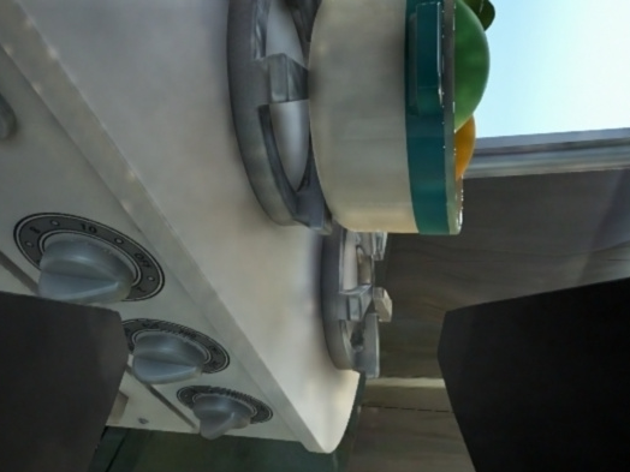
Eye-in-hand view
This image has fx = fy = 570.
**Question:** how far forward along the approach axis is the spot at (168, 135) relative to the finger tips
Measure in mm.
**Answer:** Roughly 95 mm

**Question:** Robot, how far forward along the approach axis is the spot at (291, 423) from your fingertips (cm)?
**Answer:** Roughly 13.7 cm

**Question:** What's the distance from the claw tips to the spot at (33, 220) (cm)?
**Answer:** Roughly 13.7 cm

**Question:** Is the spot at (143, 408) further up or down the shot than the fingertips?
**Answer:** Down

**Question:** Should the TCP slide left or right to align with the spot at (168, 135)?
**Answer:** Left

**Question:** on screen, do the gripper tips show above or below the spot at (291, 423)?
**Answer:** Above

